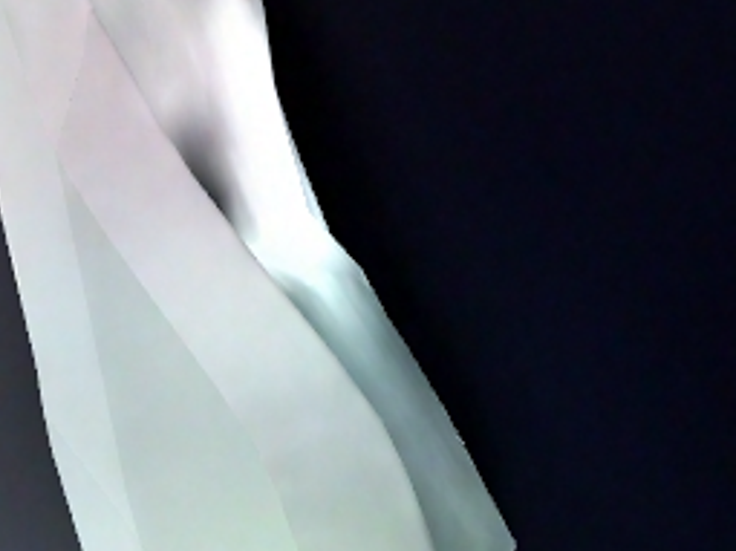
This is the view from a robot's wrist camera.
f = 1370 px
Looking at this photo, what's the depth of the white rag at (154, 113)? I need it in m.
Relative to the camera, the white rag at (154, 113) sits at a depth of 0.101 m.
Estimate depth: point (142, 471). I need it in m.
The distance between the lens and point (142, 471) is 0.113 m.
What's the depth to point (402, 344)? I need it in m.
From the viewpoint of this photo, point (402, 344) is 0.099 m away.
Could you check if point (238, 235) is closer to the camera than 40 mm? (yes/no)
No.
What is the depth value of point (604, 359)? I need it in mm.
From the viewpoint of this photo, point (604, 359) is 87 mm away.
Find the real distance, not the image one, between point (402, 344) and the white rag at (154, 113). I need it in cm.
In the real scene, point (402, 344) and the white rag at (154, 113) are separated by 2.5 cm, point to point.
